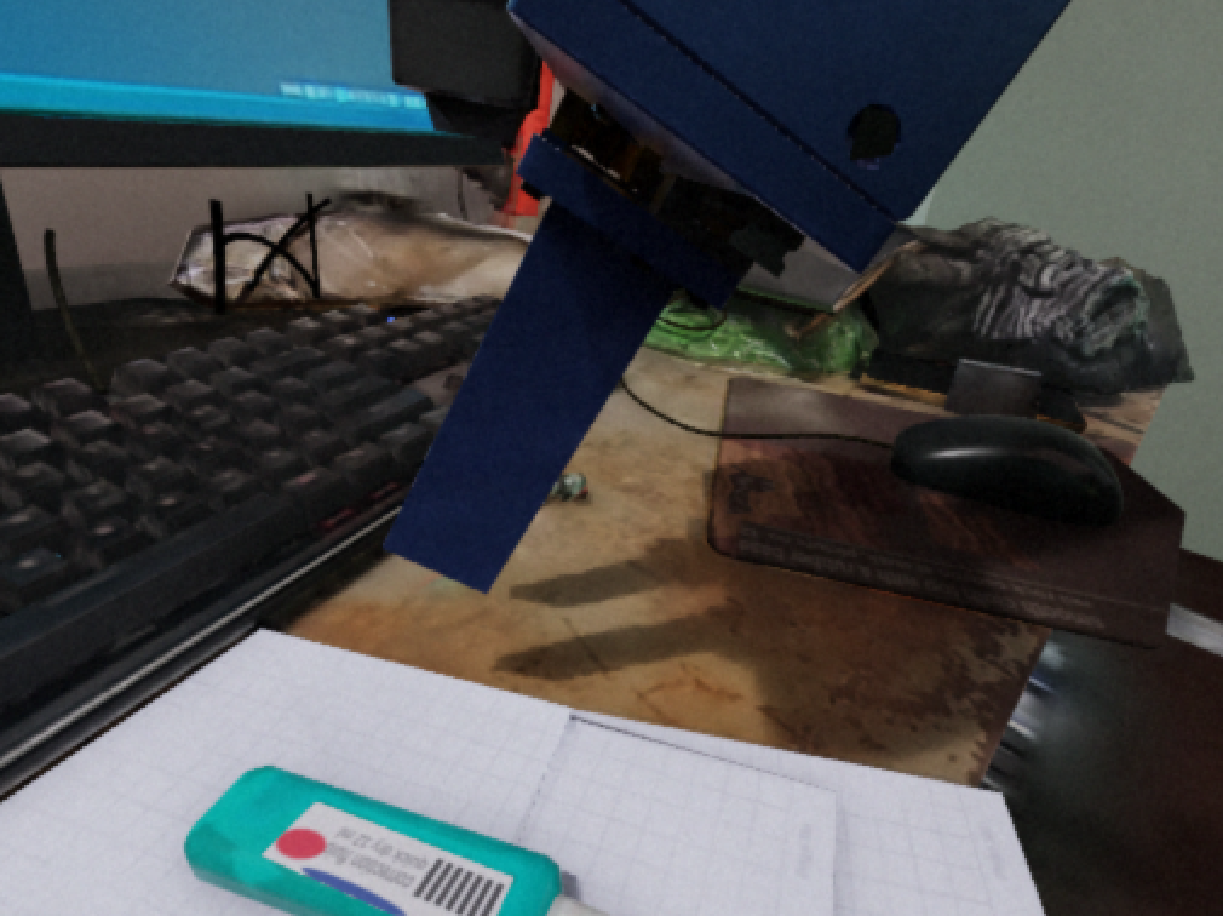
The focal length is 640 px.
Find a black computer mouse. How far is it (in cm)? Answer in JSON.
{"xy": [1040, 483], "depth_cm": 30.8}
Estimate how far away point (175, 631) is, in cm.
17.8
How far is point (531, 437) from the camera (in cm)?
13.5
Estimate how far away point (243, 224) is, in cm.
42.2
